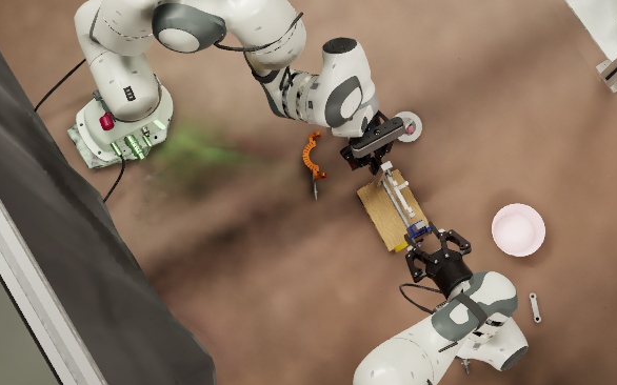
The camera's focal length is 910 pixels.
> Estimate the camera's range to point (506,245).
Approximately 2.09 m.
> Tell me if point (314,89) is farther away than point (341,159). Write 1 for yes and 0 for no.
0
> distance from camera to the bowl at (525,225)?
Approximately 2.10 m.
